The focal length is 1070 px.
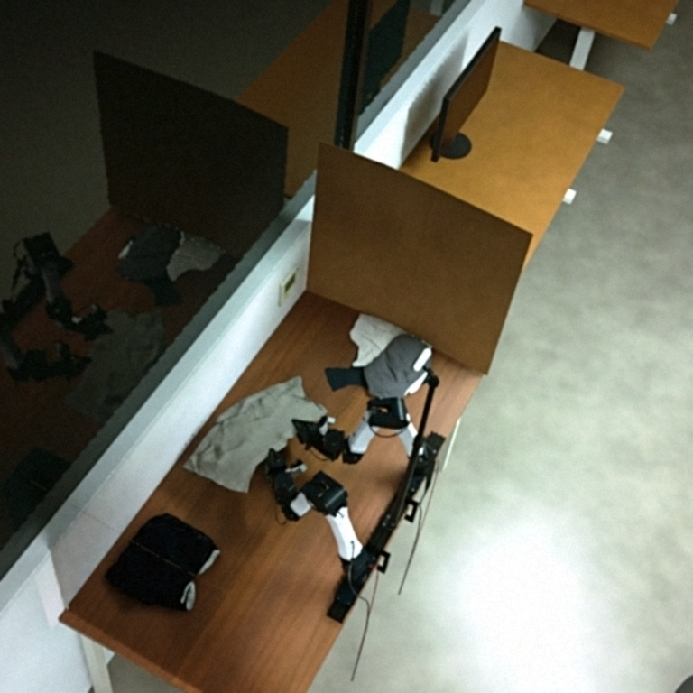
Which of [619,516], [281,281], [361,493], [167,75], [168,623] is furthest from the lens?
[619,516]

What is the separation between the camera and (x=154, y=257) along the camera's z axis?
10.010 ft

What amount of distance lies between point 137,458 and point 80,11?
1612mm

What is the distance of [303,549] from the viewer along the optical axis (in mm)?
3613

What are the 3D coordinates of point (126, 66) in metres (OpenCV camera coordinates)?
(-0.508, -0.648, 2.473)

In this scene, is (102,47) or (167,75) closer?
(102,47)

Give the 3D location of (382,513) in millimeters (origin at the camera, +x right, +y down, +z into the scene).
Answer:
(124, 583, 3725)

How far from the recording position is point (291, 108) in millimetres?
3532

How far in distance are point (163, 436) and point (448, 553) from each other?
58.93 inches

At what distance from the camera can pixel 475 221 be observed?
3638mm

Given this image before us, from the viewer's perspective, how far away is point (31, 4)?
2058 mm

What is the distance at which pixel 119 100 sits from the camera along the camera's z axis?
8.231ft

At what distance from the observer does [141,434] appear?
337.7cm

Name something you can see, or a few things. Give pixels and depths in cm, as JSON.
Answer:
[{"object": "black folded clothes", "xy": [181, 540], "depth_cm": 350.8}, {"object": "white garment", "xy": [371, 335], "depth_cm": 419.8}, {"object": "dark blue cloth", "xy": [352, 378], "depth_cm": 406.9}, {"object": "grey clothes", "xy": [234, 459], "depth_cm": 364.0}]

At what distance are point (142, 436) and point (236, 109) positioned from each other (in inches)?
41.70

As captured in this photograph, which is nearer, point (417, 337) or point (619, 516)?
point (417, 337)

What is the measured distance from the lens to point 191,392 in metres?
3.627

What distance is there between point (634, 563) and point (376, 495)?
1.407m
